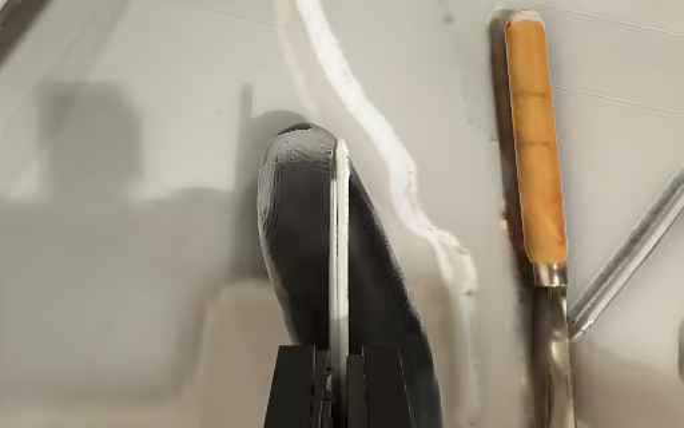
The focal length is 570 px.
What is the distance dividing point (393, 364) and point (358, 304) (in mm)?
54

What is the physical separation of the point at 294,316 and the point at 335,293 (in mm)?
48

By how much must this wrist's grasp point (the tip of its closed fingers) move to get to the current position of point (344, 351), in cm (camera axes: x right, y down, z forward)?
(0.1, -1.0, 0.3)

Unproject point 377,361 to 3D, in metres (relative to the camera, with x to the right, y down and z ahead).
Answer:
(0.006, 0.026, 0.100)

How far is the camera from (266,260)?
16.8 centimetres

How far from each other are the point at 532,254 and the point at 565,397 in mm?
44

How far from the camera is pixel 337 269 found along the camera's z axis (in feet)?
0.38

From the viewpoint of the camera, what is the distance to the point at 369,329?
0.498 ft

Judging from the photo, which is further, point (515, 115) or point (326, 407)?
point (515, 115)

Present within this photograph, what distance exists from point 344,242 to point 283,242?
0.151ft

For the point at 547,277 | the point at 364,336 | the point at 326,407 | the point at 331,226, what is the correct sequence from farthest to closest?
1. the point at 547,277
2. the point at 364,336
3. the point at 331,226
4. the point at 326,407

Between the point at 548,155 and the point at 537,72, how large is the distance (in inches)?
1.08

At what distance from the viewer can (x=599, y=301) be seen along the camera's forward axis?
0.579 feet

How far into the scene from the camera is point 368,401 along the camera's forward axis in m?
0.09

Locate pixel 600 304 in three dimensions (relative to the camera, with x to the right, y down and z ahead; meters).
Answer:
(0.080, 0.028, 0.176)

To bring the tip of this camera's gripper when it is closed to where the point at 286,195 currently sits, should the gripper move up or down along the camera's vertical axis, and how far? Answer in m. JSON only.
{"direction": "up", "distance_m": 0.042}

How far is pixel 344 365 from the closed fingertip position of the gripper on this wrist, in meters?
0.008

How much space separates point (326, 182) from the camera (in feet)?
0.53

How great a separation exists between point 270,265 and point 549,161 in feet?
0.30

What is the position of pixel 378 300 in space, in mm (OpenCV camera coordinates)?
(10, 23, 154)

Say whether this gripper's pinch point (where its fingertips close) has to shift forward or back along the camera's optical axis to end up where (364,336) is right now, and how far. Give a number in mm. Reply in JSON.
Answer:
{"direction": "forward", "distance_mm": 42}

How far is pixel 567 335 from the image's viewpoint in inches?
6.79

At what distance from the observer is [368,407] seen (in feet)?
0.30

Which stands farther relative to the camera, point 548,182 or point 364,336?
point 548,182

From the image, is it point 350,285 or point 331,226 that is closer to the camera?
point 331,226

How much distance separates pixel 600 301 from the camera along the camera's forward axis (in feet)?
0.58

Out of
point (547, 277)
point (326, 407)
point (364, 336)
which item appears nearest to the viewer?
point (326, 407)
